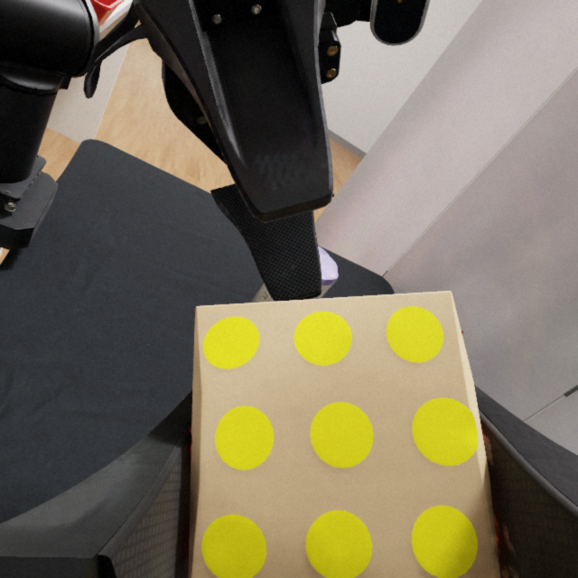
Q1. From where the camera is, is the spot at pixel (289, 480) the more distant one compared to the spot at pixel (526, 121)? (Y/N)
A1. N

Q2. Check whether the distance from the camera to the spot at pixel (11, 187) exceeds 10 inches. (Y/N)
A2. Y

Q3. Which one's nearer, the spot at pixel (333, 222) or the spot at pixel (382, 339)?
A3. the spot at pixel (382, 339)

